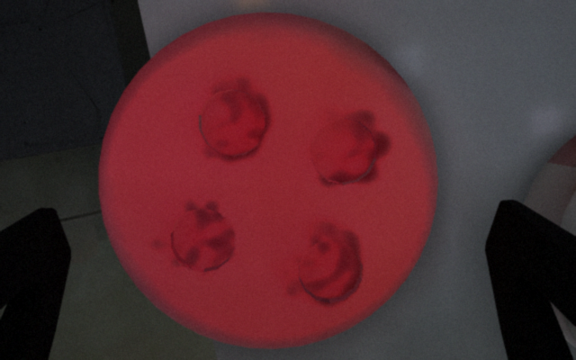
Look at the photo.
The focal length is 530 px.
Input: Tell me the gap between the fingertips and the coral round mold at [235, 193]. (in inches) Answer in a sentence.
Output: The gap between the jaw tips and the coral round mold at [235, 193] is about 0.6 inches.
Input: Exercise: find the lateral displacement from the fingertips to the point at [175, 157]. (in inches) Answer in a sentence.
Output: Compared with the fingertips, the point at [175, 157] sits off to the side by 0.9 inches to the left.
Input: How far do I shift left or right to line up with the point at [136, 165]? (in inches) Answer in a sentence.
Output: Compared with the fingertips, the point at [136, 165] sits off to the side by 1.3 inches to the left.
Input: How much approach distance remains between the fingertips and the point at [175, 157]? (in inches) Answer in a sentence.
Output: The forward offset of the point at [175, 157] from the gripper's fingertips along the gripper's pointing direction is 0.7 inches.
Input: Figure out the distance from the fingertips to the point at [284, 52]. (in inches) Answer in a sentence.
Output: The Euclidean distance from the gripper fingertips to the point at [284, 52] is 1.5 inches.
Input: Measured only along the gripper's pointing direction, how far away from the fingertips is the point at [136, 165]? (in inches) Answer in a sentence.
Output: Looking down the gripper's axis, the fingertips are behind the point at [136, 165] by 0.6 inches.
